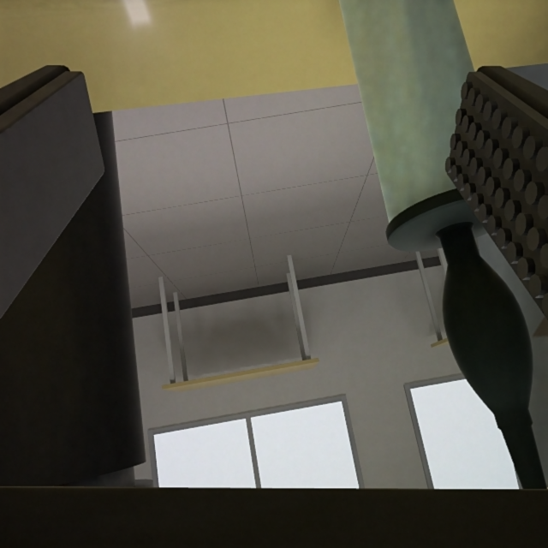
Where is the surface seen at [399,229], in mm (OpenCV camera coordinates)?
(51, -18, 196)

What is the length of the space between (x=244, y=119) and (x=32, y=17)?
1468mm

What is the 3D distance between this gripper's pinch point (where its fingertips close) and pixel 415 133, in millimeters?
107

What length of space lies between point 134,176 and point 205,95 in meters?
1.671

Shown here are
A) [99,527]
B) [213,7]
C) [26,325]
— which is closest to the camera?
[99,527]

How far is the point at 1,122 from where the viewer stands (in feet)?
0.217

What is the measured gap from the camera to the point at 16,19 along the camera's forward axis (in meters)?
0.265

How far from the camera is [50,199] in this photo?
0.077 meters

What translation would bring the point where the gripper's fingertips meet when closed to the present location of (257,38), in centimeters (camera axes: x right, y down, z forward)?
(-1.0, -11.4, 20.4)

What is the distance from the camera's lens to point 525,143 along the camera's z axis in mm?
67

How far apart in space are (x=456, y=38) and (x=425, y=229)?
82 mm

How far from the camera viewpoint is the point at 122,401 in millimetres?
369

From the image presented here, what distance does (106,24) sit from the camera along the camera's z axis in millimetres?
278

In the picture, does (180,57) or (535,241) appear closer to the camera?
(535,241)

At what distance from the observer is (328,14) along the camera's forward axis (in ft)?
0.985

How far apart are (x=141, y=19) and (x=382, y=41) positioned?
149 millimetres

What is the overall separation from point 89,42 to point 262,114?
1.441 meters

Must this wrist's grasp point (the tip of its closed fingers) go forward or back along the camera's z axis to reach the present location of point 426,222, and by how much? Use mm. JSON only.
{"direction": "forward", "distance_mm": 87}

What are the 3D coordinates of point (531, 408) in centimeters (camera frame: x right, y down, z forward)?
(26.8, 14.0, 50.5)

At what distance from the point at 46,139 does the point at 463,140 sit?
0.241ft

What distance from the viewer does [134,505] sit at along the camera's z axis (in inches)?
0.84

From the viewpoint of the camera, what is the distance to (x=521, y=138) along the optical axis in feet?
0.224

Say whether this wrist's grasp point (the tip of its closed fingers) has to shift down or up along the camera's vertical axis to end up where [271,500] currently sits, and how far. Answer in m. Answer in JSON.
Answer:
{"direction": "down", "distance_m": 0.046}

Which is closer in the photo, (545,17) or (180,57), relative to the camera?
(180,57)

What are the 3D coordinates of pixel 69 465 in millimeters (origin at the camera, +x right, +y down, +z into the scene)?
(-136, 127, 322)

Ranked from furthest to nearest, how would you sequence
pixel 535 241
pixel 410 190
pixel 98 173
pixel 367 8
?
pixel 367 8
pixel 410 190
pixel 98 173
pixel 535 241
